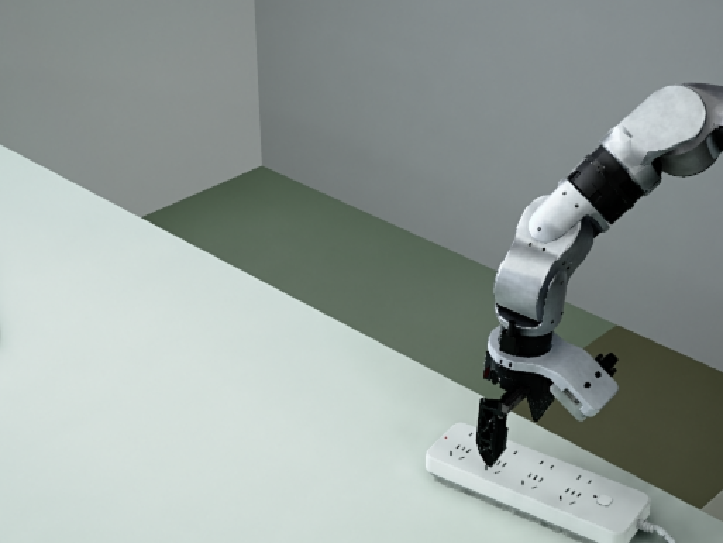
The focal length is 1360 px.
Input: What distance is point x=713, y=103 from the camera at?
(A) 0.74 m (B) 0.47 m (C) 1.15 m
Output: C
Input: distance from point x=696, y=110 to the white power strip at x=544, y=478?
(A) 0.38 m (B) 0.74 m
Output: A
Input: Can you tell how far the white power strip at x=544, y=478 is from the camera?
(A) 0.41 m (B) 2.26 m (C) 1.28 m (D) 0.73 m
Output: C
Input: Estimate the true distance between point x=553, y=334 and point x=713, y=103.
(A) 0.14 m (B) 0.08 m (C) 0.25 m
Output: C
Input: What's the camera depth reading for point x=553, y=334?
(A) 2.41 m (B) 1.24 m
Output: B
